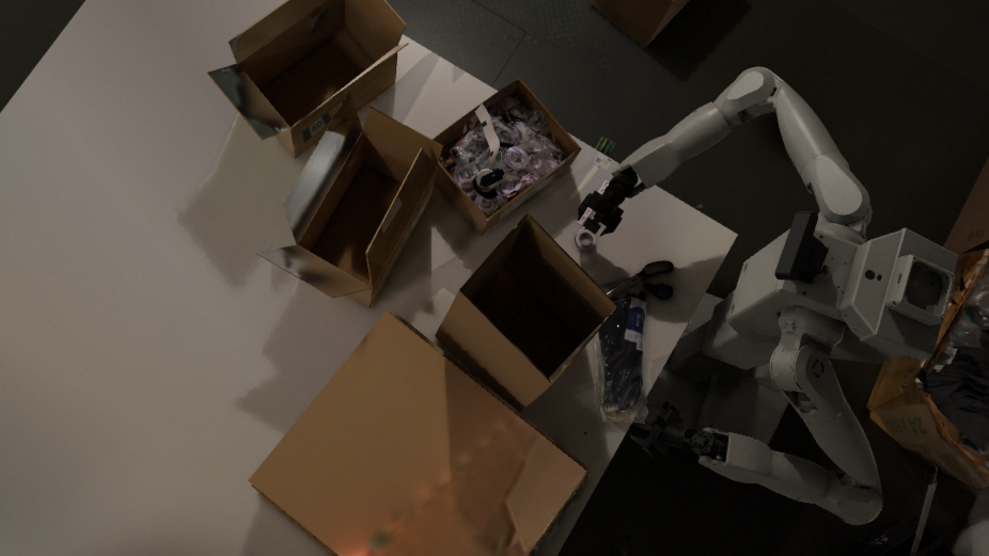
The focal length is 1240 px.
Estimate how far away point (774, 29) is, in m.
4.890
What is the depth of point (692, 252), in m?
3.686
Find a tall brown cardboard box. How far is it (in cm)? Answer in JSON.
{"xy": [509, 316], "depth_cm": 359.4}
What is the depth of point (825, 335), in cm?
298.2
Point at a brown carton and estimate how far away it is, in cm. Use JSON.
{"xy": [355, 236], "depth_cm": 361.6}
